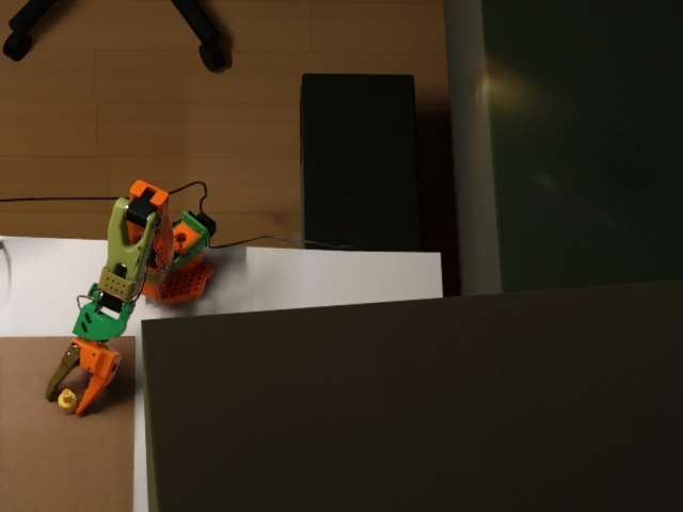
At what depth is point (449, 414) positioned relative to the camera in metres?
2.066

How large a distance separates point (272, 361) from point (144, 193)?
4.301ft

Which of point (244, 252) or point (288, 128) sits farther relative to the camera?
point (288, 128)

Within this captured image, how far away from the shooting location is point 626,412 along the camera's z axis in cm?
207.4

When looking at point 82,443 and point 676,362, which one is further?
point 82,443

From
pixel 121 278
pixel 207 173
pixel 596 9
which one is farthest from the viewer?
pixel 207 173

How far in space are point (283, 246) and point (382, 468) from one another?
2503mm

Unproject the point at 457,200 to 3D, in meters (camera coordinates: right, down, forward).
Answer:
(0.209, -0.101, 4.554)

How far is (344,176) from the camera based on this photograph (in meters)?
4.422

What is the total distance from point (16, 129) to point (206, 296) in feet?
3.895

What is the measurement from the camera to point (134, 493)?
11.110ft

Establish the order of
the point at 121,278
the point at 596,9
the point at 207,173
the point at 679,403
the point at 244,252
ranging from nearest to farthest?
the point at 679,403 < the point at 121,278 < the point at 244,252 < the point at 596,9 < the point at 207,173

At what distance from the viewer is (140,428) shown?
3.444 m

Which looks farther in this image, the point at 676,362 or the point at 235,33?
the point at 235,33

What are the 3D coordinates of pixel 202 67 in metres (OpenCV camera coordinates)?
(-0.262, -0.355, 4.750)

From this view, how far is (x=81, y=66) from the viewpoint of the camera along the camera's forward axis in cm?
473.9

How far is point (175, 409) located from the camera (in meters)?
2.057

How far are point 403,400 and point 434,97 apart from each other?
106.25 inches

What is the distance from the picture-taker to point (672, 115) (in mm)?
4048

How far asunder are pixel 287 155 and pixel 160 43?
1.162ft

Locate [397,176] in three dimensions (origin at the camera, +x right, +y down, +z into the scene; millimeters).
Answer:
(98, -140, 4427)

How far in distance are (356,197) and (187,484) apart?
7.879 feet

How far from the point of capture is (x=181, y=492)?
2.013 meters
